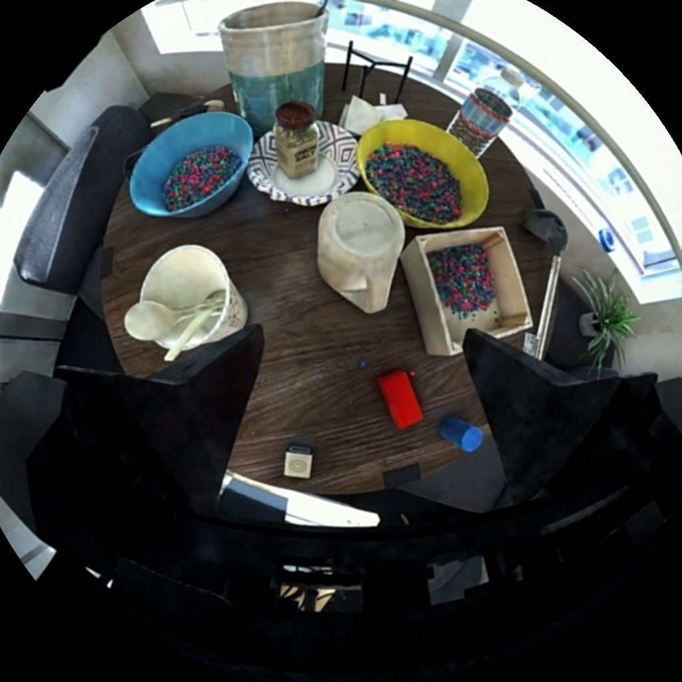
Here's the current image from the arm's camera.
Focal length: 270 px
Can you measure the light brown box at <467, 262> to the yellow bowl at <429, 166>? 0.154 m.
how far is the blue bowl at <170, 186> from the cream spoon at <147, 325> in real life 0.252 m.
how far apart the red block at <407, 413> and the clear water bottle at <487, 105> 0.385 m.
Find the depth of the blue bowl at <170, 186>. 0.285 m.
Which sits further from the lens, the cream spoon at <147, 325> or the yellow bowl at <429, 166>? The yellow bowl.
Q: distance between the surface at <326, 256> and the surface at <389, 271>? 0.059 m.
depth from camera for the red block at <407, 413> 0.288 m.
